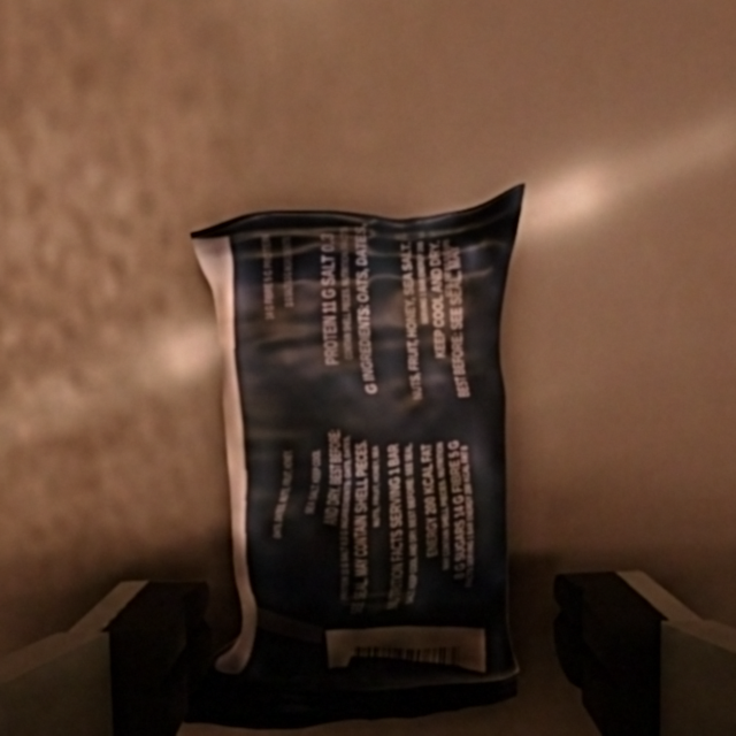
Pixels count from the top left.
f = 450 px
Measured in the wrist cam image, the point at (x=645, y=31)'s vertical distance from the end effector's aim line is 11.6 cm up.
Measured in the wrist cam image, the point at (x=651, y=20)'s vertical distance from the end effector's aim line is 11.8 cm up.
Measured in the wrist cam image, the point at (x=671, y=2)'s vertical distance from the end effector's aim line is 12.2 cm up.
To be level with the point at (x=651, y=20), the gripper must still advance 1.5 cm.
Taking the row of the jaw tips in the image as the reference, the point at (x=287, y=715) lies below it.
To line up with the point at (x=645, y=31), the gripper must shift right.
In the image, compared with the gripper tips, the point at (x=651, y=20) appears higher.
